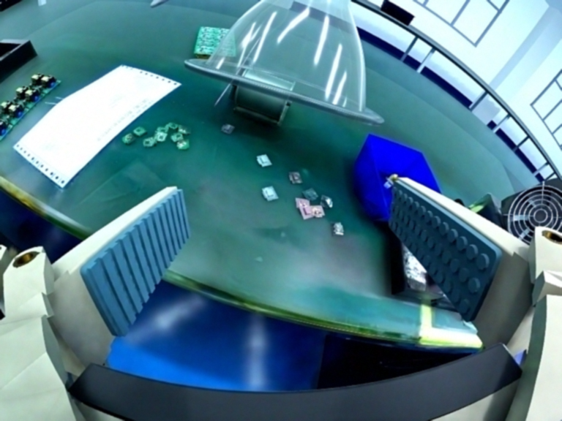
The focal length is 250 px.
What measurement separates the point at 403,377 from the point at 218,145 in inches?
11.77

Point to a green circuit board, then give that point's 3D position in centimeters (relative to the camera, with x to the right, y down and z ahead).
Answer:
(45, 82), at (-39.3, -21.3, 24.1)

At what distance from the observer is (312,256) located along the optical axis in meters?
0.250

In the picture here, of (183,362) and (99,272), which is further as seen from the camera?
(183,362)

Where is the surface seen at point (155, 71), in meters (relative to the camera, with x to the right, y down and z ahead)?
(-0.207, -0.229, 0.331)

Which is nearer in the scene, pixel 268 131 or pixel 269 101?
pixel 269 101

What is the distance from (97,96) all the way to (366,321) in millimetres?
460

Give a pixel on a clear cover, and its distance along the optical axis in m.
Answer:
[264, 56], 0.135 m

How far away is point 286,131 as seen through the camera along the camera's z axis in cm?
33.6

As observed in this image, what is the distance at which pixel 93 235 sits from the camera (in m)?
0.048

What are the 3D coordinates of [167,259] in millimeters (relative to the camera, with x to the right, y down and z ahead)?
(-35, 15, 71)

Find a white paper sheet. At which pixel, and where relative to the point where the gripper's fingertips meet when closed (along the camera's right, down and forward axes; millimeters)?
(109, 106), offset (-240, -139, 165)

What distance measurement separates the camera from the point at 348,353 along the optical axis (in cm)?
70.2

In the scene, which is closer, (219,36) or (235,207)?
(235,207)

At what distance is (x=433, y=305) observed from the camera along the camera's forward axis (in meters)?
0.259

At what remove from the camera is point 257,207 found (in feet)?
0.856

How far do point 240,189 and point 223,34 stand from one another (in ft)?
1.295

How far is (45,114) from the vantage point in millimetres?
229

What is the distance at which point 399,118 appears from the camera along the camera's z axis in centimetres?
48.2

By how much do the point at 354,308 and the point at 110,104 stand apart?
0.401 meters
